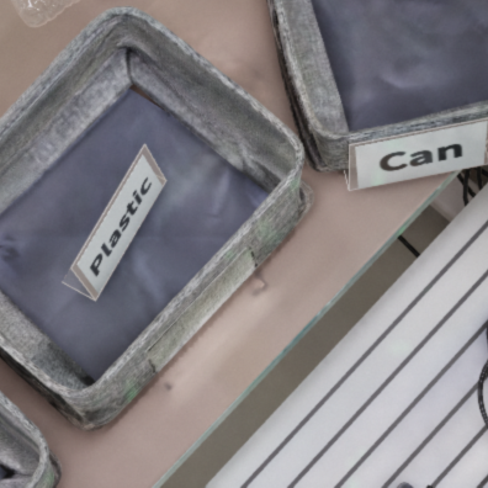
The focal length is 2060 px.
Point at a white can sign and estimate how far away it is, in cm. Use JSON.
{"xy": [365, 171], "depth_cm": 173.5}
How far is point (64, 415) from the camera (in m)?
1.721
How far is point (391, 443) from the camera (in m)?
1.835
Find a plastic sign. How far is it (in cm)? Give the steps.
Location: (94, 264)
Opposite edges: (78, 291), (155, 161)
Apparent size = √((155 - 78)² + (291 - 161)²) = 151 px
Real size ≈ 12.9 cm
Distance from the camera = focal length × real size / apparent size = 2060 × 12.9 / 151 = 176.0 cm
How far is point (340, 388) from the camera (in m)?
1.854
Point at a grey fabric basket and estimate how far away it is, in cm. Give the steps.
Location: (3, 252)
Opposite edges: (5, 112), (216, 310)
Apparent size = √((216 - 5)² + (310 - 112)²) = 289 px
Real size ≈ 24.0 cm
Distance from the camera = focal length × real size / apparent size = 2060 × 24.0 / 289 = 171.1 cm
